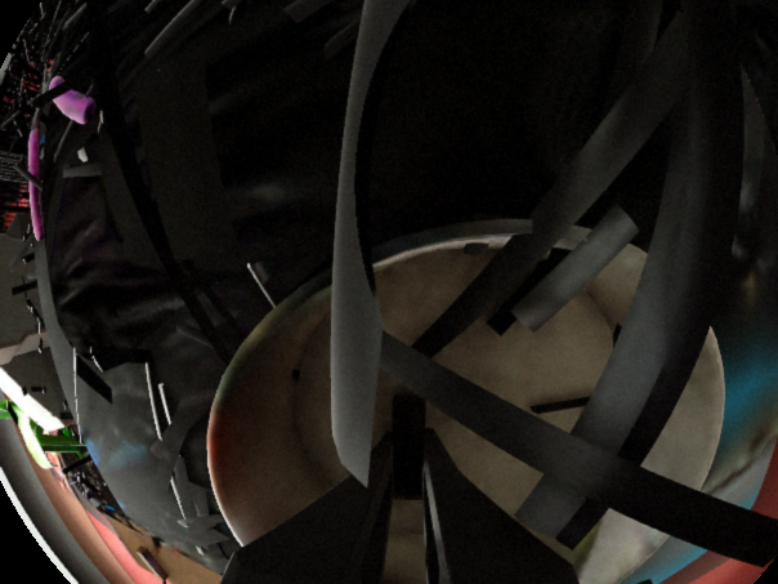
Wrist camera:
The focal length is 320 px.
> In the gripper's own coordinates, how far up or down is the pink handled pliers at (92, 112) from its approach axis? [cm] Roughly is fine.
Up: 15 centimetres.
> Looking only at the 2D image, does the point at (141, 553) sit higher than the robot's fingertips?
No.
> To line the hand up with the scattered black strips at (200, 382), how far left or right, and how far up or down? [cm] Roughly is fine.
Left: 10 centimetres / up: 0 centimetres.
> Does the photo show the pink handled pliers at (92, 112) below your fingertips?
No.
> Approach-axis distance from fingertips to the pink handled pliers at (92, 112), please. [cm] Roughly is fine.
2 centimetres.
